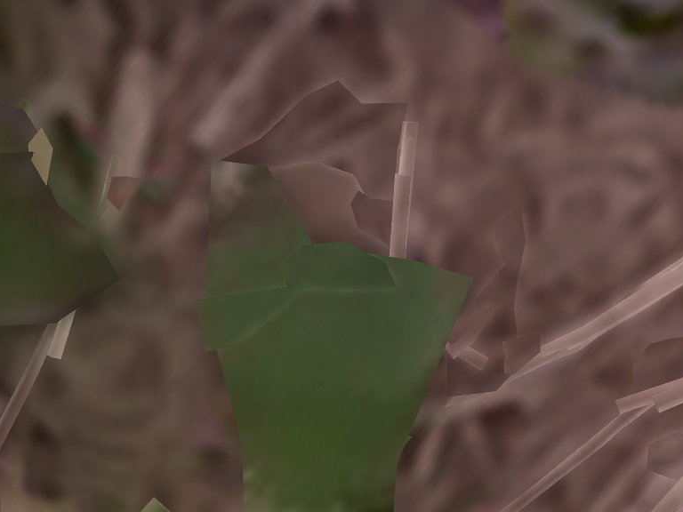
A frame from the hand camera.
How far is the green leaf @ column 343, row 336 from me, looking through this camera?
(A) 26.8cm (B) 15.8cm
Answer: (B) 15.8cm
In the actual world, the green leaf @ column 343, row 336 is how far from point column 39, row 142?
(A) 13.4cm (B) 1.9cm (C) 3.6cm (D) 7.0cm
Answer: (D) 7.0cm
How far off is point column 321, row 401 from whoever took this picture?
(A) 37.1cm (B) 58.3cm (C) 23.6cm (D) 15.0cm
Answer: (D) 15.0cm
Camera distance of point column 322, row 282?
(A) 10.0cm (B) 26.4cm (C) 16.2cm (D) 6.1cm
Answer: (C) 16.2cm
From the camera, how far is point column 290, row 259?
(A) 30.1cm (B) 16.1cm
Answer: (B) 16.1cm
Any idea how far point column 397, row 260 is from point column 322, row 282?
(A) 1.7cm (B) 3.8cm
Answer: (A) 1.7cm
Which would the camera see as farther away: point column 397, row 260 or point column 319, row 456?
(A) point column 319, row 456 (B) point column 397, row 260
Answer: (B) point column 397, row 260
